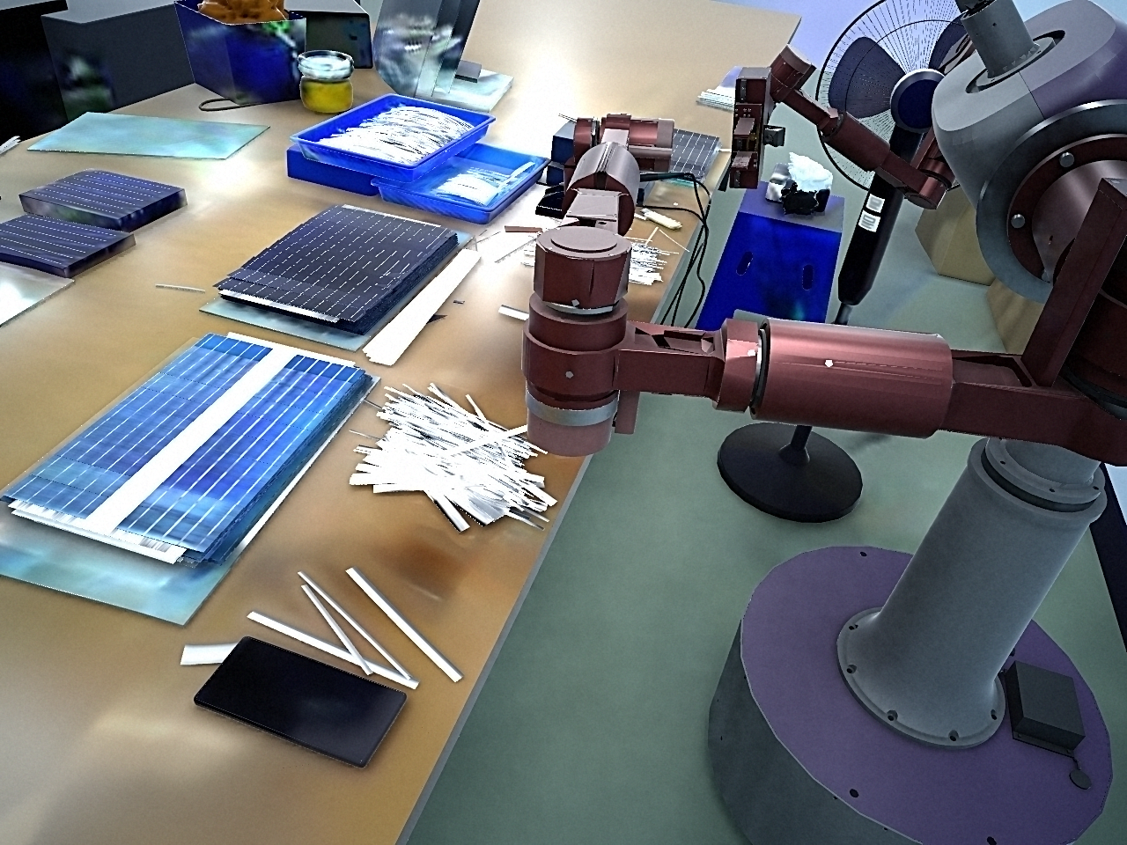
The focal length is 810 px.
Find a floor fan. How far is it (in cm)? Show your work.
Pixel: (767, 451)
Opposite edges: (717, 464), (861, 480)
Apparent size = √((861 - 717)² + (480 - 464)²) = 145 px
Actual size ≈ 37.2 cm
Distance from the camera = focal length · actual size / apparent size = 810 · 37.2 / 145 = 207.8 cm
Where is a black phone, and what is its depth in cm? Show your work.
Pixel: (363, 714)
Opposite edges: (216, 669), (387, 732)
Apparent size = √((387 - 216)² + (732 - 669)²) = 182 px
Actual size ≈ 15.0 cm
Distance from the camera = focal length · actual size / apparent size = 810 · 15.0 / 182 = 66.8 cm
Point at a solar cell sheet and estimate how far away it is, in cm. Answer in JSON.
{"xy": [328, 252], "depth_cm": 118.4}
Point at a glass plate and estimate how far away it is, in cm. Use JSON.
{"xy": [34, 555], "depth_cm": 72.2}
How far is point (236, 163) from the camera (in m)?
1.497
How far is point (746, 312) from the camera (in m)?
2.790
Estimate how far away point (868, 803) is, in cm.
108.6
